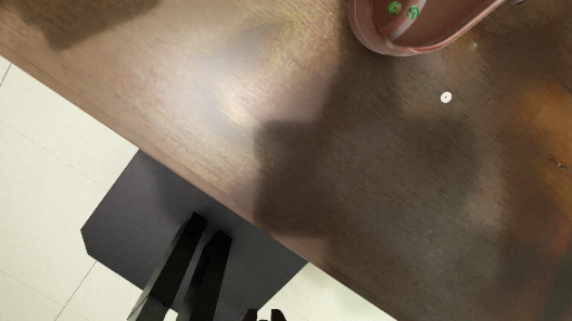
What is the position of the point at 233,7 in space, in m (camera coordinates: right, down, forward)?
(-0.028, -0.082, 0.165)

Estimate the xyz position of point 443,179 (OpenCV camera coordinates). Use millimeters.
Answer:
(96, 12, 199)

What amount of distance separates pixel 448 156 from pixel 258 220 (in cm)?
12.3

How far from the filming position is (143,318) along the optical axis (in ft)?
1.722

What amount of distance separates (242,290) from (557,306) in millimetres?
885

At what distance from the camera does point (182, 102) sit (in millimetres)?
179

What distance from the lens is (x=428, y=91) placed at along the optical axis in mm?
183

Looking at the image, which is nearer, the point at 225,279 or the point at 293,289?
the point at 225,279

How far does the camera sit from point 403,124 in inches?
7.40

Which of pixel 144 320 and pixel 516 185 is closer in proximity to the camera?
pixel 516 185

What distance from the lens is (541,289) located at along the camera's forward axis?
0.226m

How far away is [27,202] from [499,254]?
1.464 metres

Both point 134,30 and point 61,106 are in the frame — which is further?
point 61,106

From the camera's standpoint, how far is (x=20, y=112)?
3.384 feet

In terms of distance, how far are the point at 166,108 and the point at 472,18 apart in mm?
159

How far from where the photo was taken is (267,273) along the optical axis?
97.4 centimetres

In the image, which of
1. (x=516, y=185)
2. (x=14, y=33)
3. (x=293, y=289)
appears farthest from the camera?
(x=293, y=289)

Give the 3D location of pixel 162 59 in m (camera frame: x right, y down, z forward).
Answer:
(-0.070, -0.057, 0.171)

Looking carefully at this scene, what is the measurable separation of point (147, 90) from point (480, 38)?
0.187 meters

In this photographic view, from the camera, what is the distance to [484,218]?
0.208 m

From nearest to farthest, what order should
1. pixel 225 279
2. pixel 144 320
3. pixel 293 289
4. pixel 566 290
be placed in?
pixel 566 290
pixel 144 320
pixel 225 279
pixel 293 289

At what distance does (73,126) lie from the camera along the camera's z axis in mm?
1054

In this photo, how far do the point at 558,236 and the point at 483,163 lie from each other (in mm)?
76
